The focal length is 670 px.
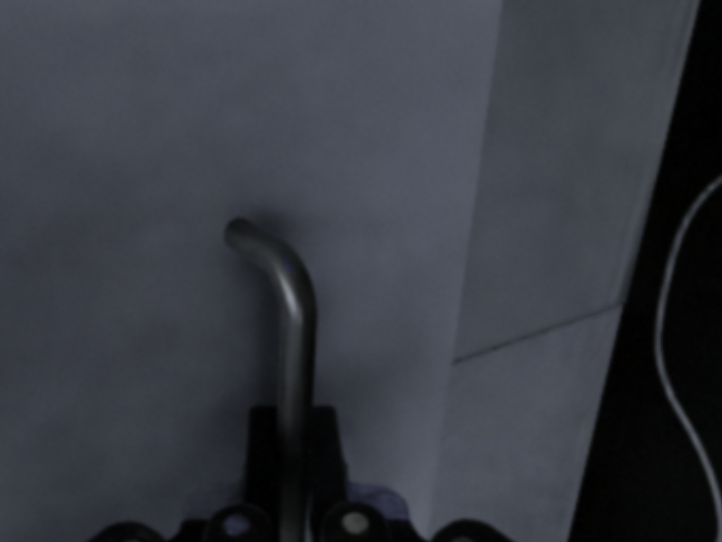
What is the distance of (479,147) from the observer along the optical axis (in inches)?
7.54

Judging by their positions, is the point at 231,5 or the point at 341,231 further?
the point at 341,231

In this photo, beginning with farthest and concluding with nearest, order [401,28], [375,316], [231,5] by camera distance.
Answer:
[375,316] > [401,28] > [231,5]

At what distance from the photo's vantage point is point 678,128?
811mm

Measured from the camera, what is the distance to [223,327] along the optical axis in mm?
157

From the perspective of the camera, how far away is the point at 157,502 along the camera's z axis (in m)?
0.162

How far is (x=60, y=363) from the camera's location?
133 mm

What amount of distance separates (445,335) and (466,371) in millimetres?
458

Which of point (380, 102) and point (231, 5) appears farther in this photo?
point (380, 102)

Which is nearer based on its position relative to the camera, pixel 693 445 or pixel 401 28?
pixel 401 28

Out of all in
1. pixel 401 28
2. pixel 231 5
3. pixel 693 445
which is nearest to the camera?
pixel 231 5

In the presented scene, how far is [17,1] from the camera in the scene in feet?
0.352

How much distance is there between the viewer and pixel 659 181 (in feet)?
2.754

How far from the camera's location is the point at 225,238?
0.486 feet

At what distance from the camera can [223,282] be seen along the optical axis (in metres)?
0.153

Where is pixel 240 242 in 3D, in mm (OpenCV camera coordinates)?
(-26, -6, 143)

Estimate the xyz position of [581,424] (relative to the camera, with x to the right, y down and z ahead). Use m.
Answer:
(0.256, 0.182, 0.834)

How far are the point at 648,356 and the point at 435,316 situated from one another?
771mm

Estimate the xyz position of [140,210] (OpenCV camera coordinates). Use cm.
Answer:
(-4.6, -1.2, 13.4)

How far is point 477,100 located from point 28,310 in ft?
0.410

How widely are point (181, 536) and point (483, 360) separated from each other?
0.568 meters

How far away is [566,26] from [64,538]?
1.802ft

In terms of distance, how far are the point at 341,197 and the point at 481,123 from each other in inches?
1.92
